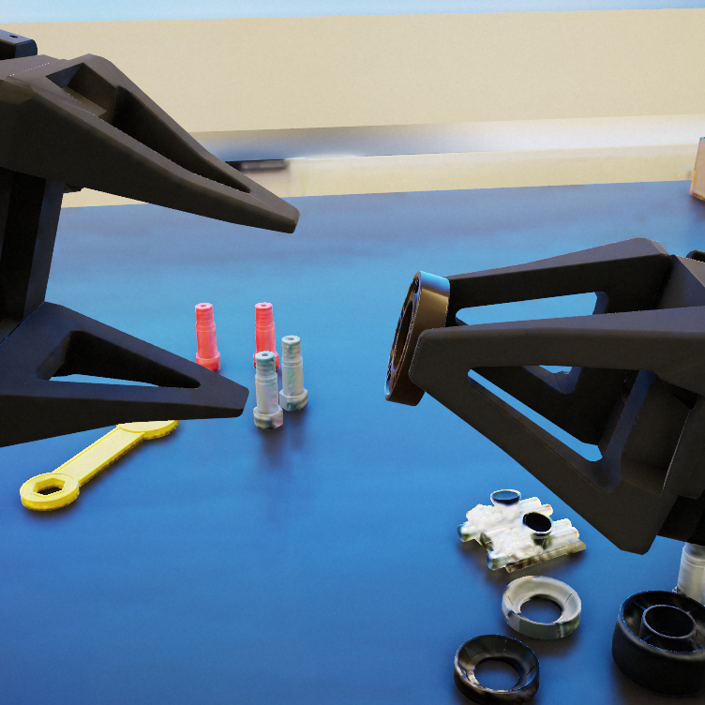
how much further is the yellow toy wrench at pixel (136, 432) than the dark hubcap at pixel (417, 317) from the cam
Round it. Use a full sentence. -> Subtracting the depth of the dark hubcap at pixel (417, 317) from that of the yellow toy wrench at pixel (136, 432) gives 38 cm.
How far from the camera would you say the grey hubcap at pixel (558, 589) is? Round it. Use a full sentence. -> The camera is separated from the grey hubcap at pixel (558, 589) by 48 cm.
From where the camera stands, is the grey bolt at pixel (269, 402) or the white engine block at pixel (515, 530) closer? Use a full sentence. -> Of the white engine block at pixel (515, 530) and the grey bolt at pixel (269, 402), the one nearer the lens is the white engine block.
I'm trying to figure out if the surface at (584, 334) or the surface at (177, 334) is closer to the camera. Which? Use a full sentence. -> Comparing the surface at (584, 334) and the surface at (177, 334), the smaller distance from the camera belongs to the surface at (584, 334).
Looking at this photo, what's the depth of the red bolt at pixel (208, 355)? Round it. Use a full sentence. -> Measured from the camera, the red bolt at pixel (208, 355) is 73 cm away.
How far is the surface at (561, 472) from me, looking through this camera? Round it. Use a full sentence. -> Seen from the camera, the surface at (561, 472) lies at a depth of 25 cm.
